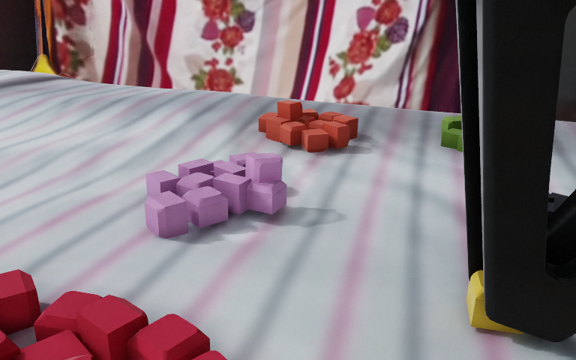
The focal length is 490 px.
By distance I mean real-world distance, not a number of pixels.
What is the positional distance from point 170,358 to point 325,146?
152 millimetres

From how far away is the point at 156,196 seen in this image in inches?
5.48

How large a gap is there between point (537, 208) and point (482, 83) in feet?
0.079

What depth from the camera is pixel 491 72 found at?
0.072 m

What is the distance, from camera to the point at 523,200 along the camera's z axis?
0.271 ft

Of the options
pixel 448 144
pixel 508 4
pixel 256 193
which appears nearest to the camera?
pixel 508 4

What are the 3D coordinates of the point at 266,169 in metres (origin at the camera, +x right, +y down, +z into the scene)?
(-0.007, -0.003, 0.154)

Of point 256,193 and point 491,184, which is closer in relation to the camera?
point 491,184

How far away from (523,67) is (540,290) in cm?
4.3

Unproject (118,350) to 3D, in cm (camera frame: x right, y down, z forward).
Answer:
(-2.9, 2.9, 8.3)

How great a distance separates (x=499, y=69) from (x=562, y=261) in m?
0.049

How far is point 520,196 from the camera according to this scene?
0.271ft

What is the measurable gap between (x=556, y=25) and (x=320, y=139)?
15.6cm

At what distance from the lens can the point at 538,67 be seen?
0.069m

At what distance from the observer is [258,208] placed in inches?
6.07

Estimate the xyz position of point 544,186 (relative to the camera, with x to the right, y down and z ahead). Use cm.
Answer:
(4.2, 0.1, 8.0)

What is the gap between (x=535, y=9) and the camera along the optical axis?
0.064 metres

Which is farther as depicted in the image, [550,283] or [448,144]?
[448,144]

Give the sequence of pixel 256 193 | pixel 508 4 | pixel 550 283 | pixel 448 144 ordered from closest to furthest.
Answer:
1. pixel 508 4
2. pixel 550 283
3. pixel 256 193
4. pixel 448 144

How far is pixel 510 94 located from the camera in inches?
2.86

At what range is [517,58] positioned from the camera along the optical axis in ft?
0.227

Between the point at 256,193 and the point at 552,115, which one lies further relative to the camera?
the point at 256,193

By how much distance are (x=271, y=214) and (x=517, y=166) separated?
0.085 m
